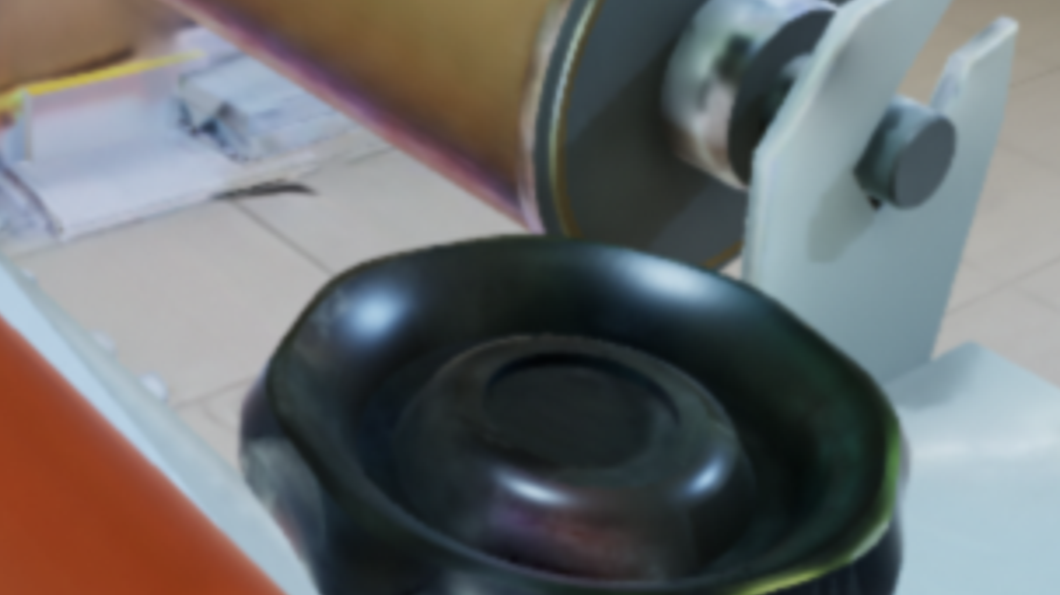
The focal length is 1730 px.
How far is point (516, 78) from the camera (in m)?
0.289
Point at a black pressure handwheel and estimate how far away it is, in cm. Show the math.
Position in the image: (421, 442)
Endpoints: (241, 470), (909, 470)
Apparent span = 909 - 241 = 668 px
Physical span ≈ 7.3 cm
Depth = focal length × physical span / apparent span = 1730 × 7.3 / 668 = 18.9 cm
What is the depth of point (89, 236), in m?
2.362
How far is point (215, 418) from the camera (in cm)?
200.9
